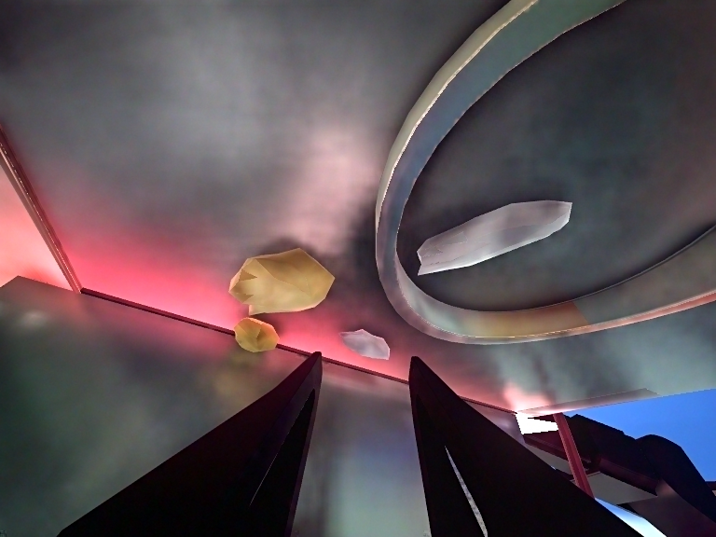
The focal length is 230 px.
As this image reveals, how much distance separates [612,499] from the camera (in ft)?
1.209

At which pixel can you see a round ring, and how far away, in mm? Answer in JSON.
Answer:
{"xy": [492, 40], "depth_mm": 28}

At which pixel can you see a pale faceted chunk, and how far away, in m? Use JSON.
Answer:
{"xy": [374, 344], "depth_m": 0.099}

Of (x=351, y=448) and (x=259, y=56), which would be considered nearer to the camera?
(x=259, y=56)

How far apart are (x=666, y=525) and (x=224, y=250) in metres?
0.704

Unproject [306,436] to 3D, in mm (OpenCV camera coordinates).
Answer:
(-19, 60, 81)

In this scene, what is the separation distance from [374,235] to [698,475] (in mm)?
676

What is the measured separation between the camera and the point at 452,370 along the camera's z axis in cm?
12.9

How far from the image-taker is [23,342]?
0.246 ft

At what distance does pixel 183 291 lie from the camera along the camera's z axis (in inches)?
3.42

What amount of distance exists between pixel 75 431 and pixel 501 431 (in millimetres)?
124

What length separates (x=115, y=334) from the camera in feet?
0.287

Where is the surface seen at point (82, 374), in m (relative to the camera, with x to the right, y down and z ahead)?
(-0.095, 0.036, 0.078)

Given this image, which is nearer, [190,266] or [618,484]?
[190,266]

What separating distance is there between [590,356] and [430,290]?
0.316 feet

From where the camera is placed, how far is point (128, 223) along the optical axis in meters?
0.064

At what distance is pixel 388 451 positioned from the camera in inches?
4.57

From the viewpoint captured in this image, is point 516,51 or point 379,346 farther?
point 379,346

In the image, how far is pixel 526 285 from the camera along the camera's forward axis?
74mm
